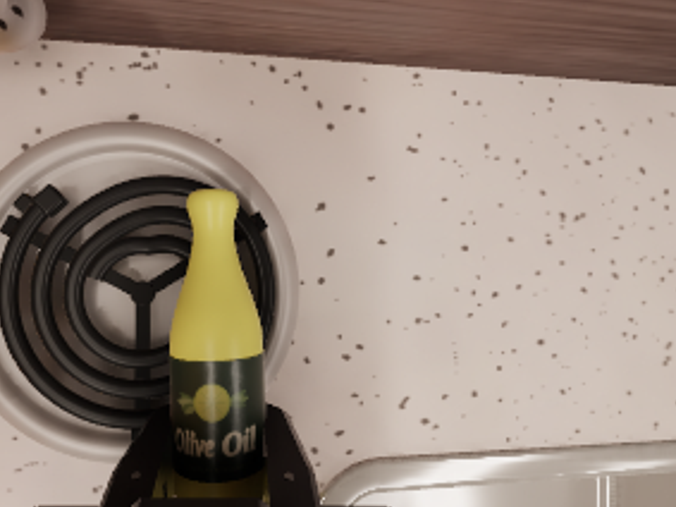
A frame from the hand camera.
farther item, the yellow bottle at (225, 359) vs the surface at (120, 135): The surface at (120, 135).
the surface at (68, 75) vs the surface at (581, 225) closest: The surface at (68, 75).
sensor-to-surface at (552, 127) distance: 233 mm.
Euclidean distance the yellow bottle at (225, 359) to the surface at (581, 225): 190 mm.
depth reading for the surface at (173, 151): 160 mm.
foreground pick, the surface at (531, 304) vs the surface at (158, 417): The surface at (158, 417).
